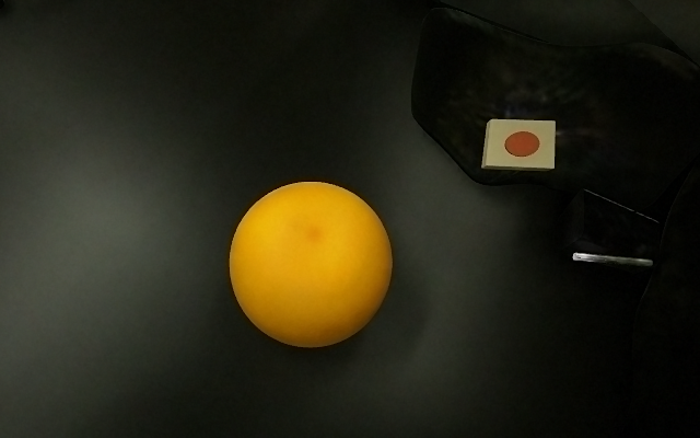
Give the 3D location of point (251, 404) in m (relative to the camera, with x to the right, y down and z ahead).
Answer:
(-0.046, 0.087, 0.230)

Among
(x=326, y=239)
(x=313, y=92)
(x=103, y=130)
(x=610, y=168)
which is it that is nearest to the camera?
(x=326, y=239)

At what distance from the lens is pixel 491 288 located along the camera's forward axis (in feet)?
0.89

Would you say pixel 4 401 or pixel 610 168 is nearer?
pixel 4 401

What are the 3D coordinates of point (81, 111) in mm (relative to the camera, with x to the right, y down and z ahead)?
(-162, -65, 298)

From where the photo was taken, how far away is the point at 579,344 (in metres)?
0.26

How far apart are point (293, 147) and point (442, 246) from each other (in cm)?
10.7

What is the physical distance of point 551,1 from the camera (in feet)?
1.01

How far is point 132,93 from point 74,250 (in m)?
0.11

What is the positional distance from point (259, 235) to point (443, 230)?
11.7 centimetres

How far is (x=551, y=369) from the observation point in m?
0.25

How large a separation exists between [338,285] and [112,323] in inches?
4.72

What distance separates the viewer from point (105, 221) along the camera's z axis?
26.6cm

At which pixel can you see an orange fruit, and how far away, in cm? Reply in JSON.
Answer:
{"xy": [289, 275], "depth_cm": 20.4}

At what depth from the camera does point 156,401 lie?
227mm

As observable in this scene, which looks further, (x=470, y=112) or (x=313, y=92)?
(x=313, y=92)

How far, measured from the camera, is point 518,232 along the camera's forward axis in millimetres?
288

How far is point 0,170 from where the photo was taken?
0.27m
